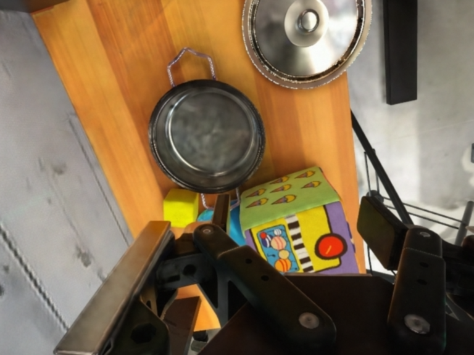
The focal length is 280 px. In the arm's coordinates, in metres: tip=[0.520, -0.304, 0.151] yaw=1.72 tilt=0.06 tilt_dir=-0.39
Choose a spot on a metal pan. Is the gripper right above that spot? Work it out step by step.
Metal pan: at (191, 116)
Spot straight below the gripper: (278, 145)
Error right in the picture: about -0.081 m
Error up in the picture: about 0.027 m
Picture right, in the arm's axes = (cos(yaw), sin(yaw)) = (cos(1.72), sin(1.72)) = (-0.149, 0.989)
Picture up, in the arm's axes = (-sin(yaw), cos(yaw)) = (-0.989, -0.149)
Move = error right * picture right + error up * picture up = -0.081 * (-0.149, 0.989) + 0.027 * (-0.989, -0.149) = (-0.015, -0.084) m
Target = tip + move = (0.520, -0.304) + (-0.015, -0.084) = (0.505, -0.388) m
Length of the move = sqrt((-0.015)^2 + (-0.084)^2) = 0.085 m
Lined up (within 0.02 m)? 0.085 >= 0.02, so no
